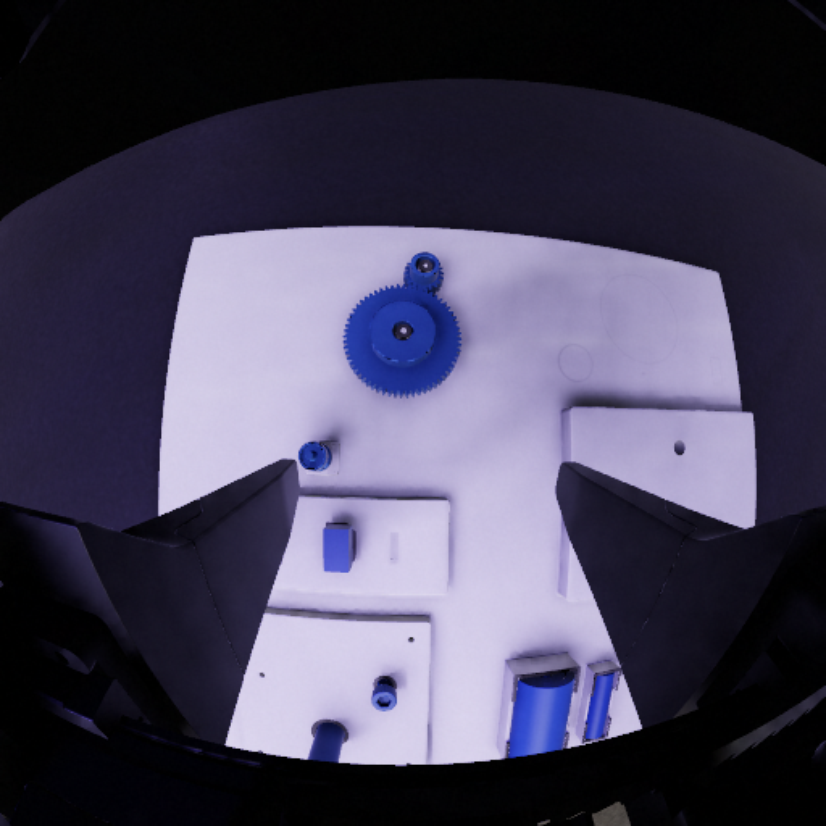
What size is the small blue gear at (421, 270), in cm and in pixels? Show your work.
True span ≈ 2.2 cm
Endpoints: (406, 266), (443, 277)
Apparent span = √((443 − 406)² + (277 − 266)²) = 39 px
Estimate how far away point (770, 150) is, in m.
0.284
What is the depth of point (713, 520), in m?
0.062
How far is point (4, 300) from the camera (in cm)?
22.3
